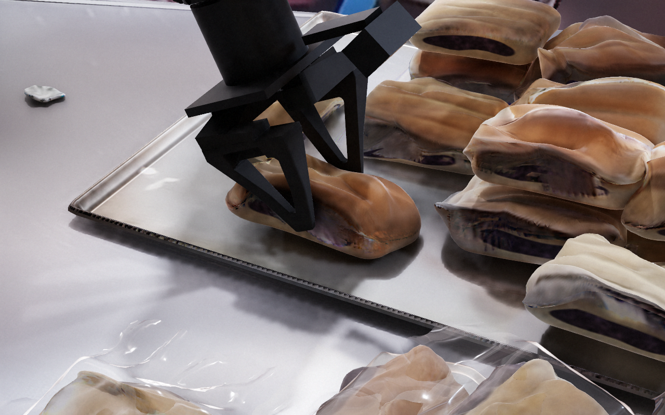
<question>Next, the distance between the pale filled bun at pixel (606, 300) and the white scrap at pixel (38, 93).
A: 20 inches
B: 9 inches
C: 13 inches</question>
<answer>A</answer>
<question>Distance of the surface at (76, 341) relative to the surface at (559, 318)?
A: 11 inches
B: 7 inches
C: 5 inches
D: 3 inches</question>
<answer>A</answer>
<question>What's the camera depth reading for the white scrap at pixel (38, 93)?
A: 130 inches
B: 65 inches
C: 92 inches
D: 46 inches</question>
<answer>D</answer>
<question>Determine the distance from the surface at (534, 94) to the surface at (449, 52).
A: 3 inches
B: 5 inches</question>
<answer>B</answer>
<question>depth from camera for the surface at (226, 146)
A: 71 inches
B: 19 inches
C: 37 inches</question>
<answer>C</answer>
<question>Which is closest to the camera between the surface at (510, 77) and the pale filled bun at pixel (606, 300)?
A: the pale filled bun at pixel (606, 300)
B: the surface at (510, 77)</question>
<answer>A</answer>
